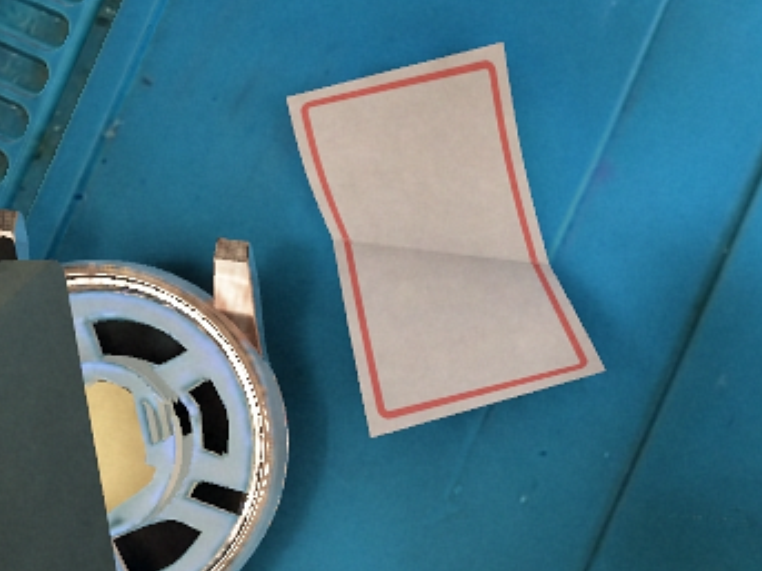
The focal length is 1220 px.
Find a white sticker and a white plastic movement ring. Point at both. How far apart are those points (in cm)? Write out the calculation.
White sticker: pixel (458, 172), depth ≈ 15.1 cm
White plastic movement ring: pixel (176, 501), depth ≈ 14.3 cm
Offset across the image ≈ 5.1 cm
Depth offset = 15.1 - 14.3 = 0.8 cm
Total distance = √(offset across the image² + depth offset²) = √(5.1² + 0.8²) = 5.2 cm
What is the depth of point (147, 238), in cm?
15.5
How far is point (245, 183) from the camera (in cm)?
15.5
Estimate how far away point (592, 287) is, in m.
0.152
